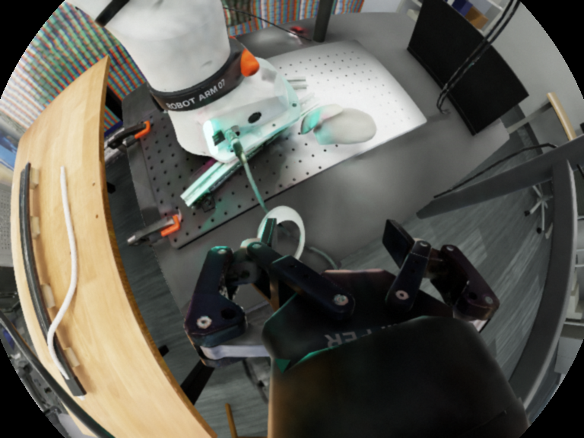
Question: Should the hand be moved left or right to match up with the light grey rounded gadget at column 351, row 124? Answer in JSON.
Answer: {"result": "right"}

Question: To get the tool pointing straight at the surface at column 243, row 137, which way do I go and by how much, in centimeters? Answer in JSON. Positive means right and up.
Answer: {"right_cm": -10.8, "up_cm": 5.9}

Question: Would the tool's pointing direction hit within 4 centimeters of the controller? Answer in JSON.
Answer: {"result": false}

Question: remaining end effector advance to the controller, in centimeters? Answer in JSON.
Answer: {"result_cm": 9.4}

